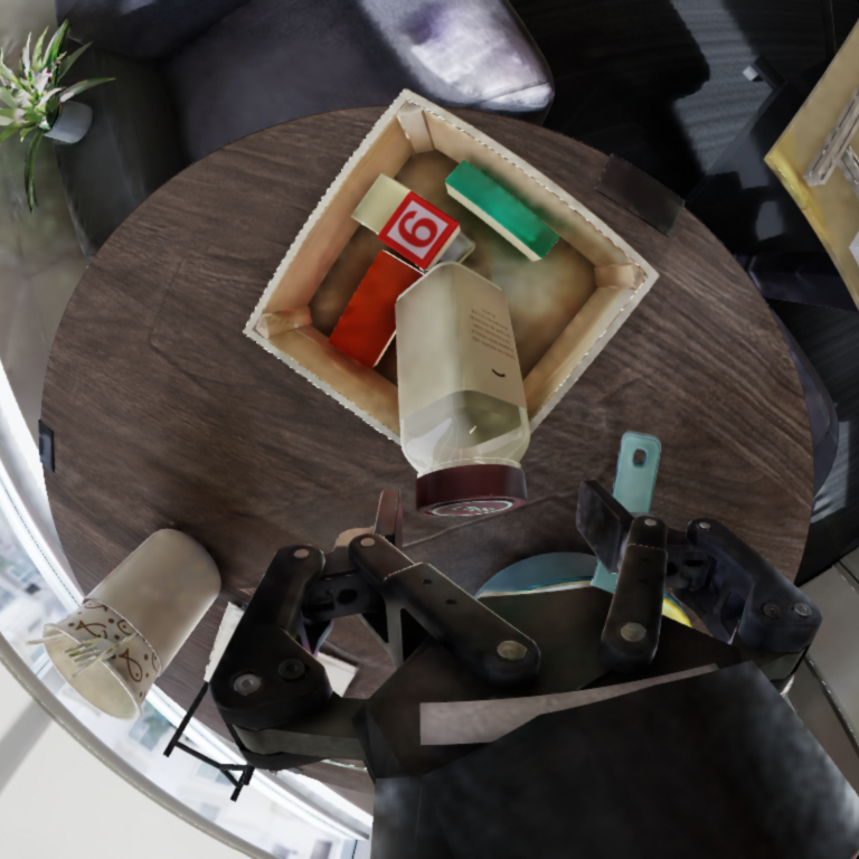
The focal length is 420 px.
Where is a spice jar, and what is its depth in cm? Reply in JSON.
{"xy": [466, 400], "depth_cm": 14.9}
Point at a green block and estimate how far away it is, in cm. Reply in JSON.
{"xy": [535, 238], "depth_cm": 17.5}
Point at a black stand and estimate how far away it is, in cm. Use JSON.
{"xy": [244, 779], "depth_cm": 27.3}
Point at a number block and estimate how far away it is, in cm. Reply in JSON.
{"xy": [426, 238], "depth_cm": 16.1}
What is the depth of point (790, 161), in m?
0.35
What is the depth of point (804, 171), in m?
0.35
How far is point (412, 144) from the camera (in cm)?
17.7
